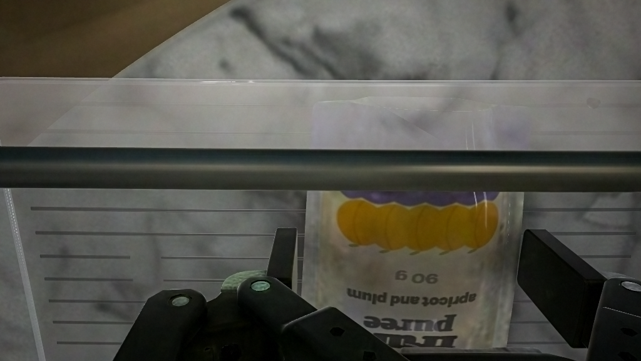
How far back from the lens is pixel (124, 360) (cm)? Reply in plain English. I'd say 8.7 centimeters.
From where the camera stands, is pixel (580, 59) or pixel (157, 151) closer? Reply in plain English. Pixel (157, 151).
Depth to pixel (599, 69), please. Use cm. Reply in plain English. Somewhere near 16.0 centimeters.
